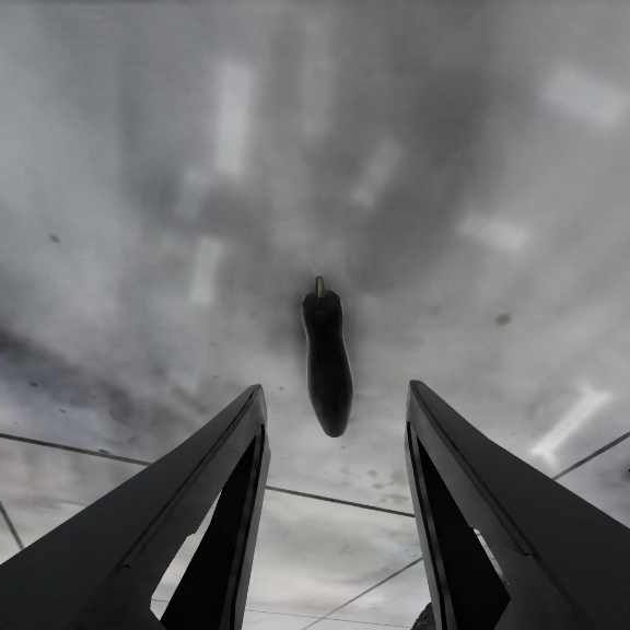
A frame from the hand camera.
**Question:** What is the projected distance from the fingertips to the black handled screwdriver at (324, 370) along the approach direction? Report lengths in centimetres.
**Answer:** About 4 centimetres along the axis.

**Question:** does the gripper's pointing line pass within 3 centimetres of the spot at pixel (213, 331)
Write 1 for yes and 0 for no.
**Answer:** 0

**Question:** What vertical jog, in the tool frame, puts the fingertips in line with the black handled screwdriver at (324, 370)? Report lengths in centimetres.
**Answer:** Move 2 centimetres down.

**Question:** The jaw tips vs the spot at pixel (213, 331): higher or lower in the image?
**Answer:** In the image, the jaw tips appear lower than the spot at pixel (213, 331).

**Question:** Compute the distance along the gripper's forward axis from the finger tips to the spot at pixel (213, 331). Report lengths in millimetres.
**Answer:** 59 millimetres forward.

